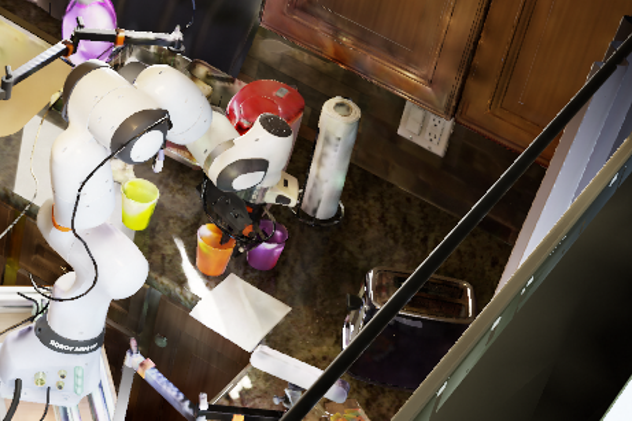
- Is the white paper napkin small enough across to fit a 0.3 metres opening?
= yes
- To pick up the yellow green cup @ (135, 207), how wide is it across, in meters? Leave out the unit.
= 0.07
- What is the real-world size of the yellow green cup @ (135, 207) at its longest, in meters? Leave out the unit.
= 0.11
